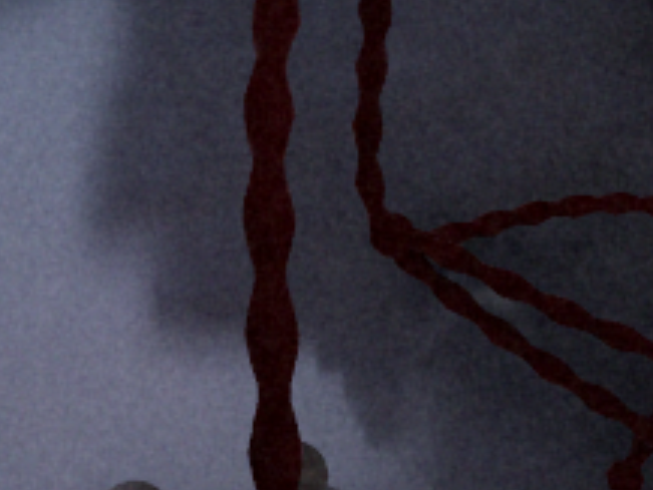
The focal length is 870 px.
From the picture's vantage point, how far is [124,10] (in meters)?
0.151

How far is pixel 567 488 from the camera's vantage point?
125 millimetres

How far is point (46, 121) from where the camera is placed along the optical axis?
14.5 cm

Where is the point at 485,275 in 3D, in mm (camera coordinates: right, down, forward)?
(17, 3, 90)

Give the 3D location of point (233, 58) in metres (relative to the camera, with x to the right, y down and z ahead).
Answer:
(-0.015, -0.031, 0.148)

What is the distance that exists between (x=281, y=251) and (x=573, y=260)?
0.322 feet

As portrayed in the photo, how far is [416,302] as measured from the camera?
13.4 centimetres

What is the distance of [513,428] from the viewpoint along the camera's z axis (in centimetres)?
12.8

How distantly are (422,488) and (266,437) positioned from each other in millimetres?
85

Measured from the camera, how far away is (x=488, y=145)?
0.142 metres

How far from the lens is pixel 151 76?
0.147m

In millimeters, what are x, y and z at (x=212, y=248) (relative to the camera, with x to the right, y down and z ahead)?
(-18, 1, 138)

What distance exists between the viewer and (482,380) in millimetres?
130

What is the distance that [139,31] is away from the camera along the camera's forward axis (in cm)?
15.0
